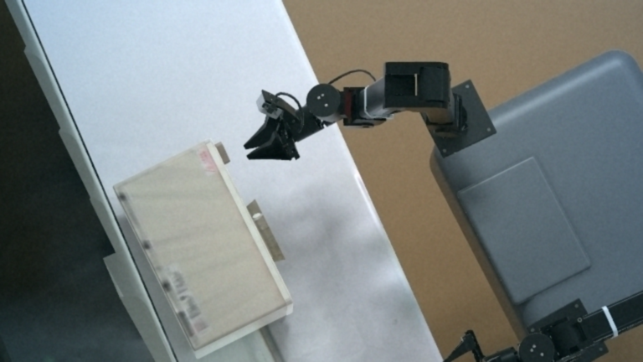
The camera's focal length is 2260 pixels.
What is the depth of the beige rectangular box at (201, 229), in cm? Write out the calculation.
Real size ≈ 37.0 cm
Edge pixels: (166, 159), (252, 331)
Apparent size = √((252 − 166)² + (331 − 159)²) = 192 px
Distance from the camera = focal length × real size / apparent size = 2260 × 37.0 / 192 = 435.5 cm
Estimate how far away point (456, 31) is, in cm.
536.1
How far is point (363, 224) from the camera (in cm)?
453.0
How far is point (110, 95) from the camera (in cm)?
456.5
